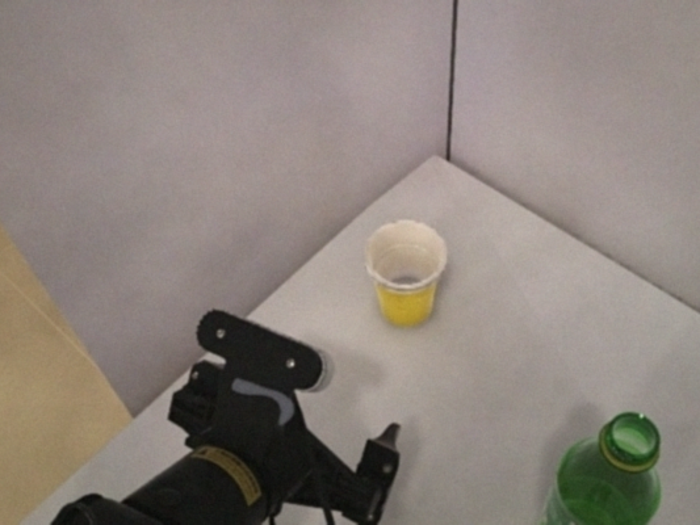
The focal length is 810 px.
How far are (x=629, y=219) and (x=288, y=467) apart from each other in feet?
1.458

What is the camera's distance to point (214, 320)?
0.454 metres

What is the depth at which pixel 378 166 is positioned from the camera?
2.691ft

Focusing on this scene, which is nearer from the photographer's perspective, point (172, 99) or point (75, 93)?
point (75, 93)

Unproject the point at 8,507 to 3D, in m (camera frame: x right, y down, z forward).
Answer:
(-0.611, 0.439, 1.437)

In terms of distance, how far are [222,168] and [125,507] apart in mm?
327

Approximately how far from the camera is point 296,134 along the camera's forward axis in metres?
0.691

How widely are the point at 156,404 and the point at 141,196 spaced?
0.228 m

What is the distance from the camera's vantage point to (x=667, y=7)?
58.2 cm

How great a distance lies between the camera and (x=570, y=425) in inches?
27.63

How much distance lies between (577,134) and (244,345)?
0.421m

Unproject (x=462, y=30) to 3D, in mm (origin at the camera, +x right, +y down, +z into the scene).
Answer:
(105, -216, 762)

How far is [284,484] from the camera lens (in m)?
0.450

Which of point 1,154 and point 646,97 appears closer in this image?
point 1,154

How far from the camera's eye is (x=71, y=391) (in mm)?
1562

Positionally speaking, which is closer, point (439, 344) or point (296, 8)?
point (296, 8)

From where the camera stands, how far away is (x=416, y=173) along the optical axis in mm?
876

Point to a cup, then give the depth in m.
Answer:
[414,260], 0.763 m
